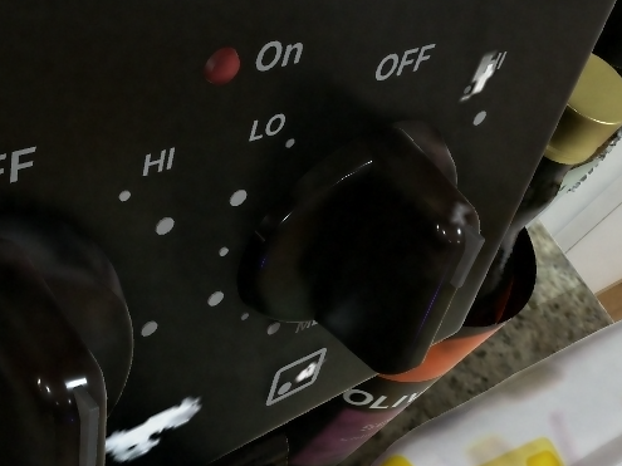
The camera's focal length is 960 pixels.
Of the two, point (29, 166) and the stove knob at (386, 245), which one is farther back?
the stove knob at (386, 245)
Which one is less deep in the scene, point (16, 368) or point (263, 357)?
point (16, 368)
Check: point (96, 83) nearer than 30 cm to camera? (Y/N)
Y
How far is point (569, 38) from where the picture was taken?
about 19.9 cm
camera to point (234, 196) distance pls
about 16.1 cm
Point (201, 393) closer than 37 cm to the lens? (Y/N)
Y
